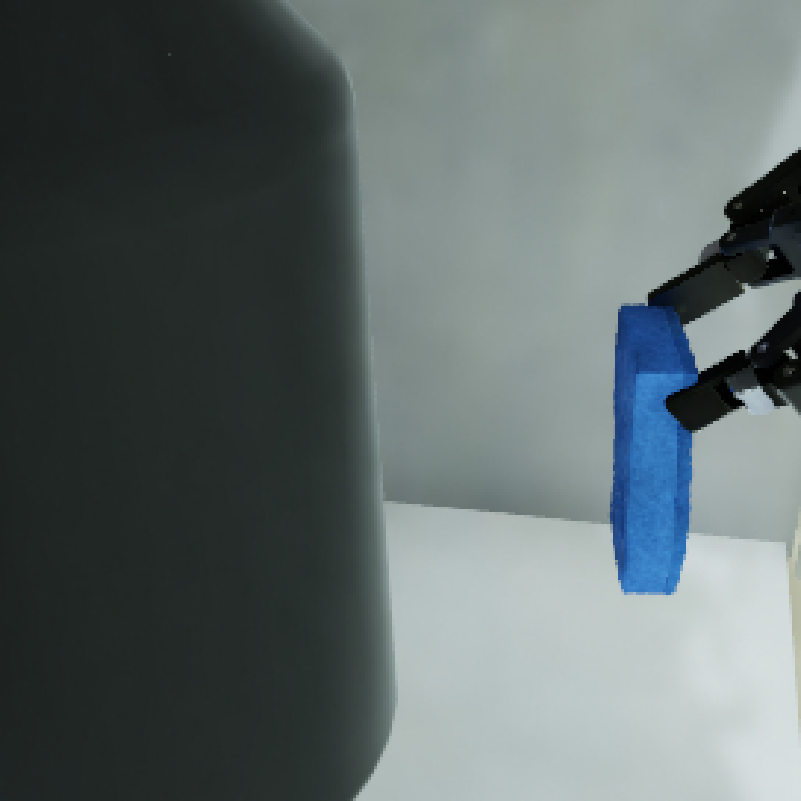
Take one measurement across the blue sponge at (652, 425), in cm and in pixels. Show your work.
Real size ~ 12.4 cm
Opposite edges: (645, 594), (658, 309)
Size in pixels = sqrt((658 - 645)**2 + (594 - 309)**2) = 285 px
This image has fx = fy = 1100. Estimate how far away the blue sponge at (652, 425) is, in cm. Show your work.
Depth = focal length * real size / size in pixels = 1100 * 12.4 / 285 = 47.9 cm
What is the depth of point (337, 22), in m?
0.662
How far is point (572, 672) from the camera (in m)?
0.682
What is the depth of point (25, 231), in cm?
21.3
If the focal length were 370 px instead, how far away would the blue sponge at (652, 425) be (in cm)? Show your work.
Depth = focal length * real size / size in pixels = 370 * 12.4 / 285 = 16.1 cm
